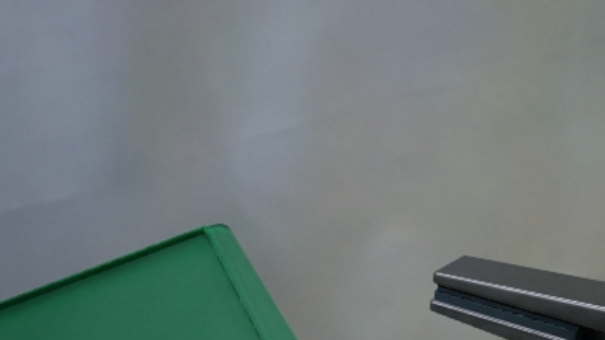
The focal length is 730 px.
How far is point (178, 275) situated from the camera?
34.2 centimetres

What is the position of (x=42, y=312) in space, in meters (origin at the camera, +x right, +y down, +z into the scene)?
(-0.122, 0.067, 0.336)

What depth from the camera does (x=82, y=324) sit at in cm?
32.4

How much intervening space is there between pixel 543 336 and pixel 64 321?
215mm

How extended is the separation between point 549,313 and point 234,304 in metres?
0.150

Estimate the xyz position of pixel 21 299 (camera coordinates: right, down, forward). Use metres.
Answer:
(-0.136, 0.063, 0.345)

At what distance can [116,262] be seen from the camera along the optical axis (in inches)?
14.00

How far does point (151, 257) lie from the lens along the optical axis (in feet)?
1.175

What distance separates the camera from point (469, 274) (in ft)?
0.733

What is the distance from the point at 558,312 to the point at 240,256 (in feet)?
0.578

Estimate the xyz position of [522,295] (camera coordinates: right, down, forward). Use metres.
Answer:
(0.062, 0.036, 0.210)

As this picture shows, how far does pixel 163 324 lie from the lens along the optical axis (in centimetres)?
31.4

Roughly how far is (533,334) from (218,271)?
16.7 cm

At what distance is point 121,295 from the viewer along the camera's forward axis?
1.104 feet

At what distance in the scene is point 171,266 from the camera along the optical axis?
349 mm

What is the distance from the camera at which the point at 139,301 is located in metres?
0.330
